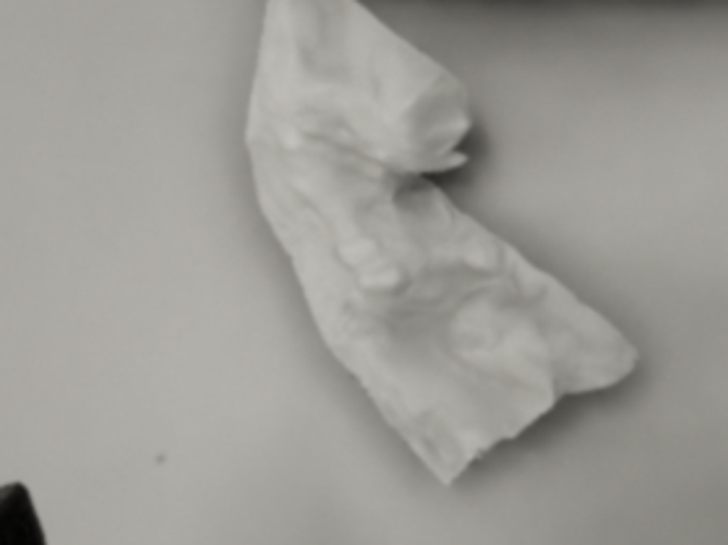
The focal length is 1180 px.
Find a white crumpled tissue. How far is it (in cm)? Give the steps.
Location: (322, 100)
Edges: (266, 15), (529, 422)
Apparent span = √((529 − 266)² + (422 − 15)²) = 485 px
Actual span ≈ 9.3 cm
Depth = focal length × actual span / apparent span = 1180 × 9.3 / 485 = 22.6 cm
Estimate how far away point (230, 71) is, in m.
0.261
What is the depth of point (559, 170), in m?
0.251
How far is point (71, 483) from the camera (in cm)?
23.7
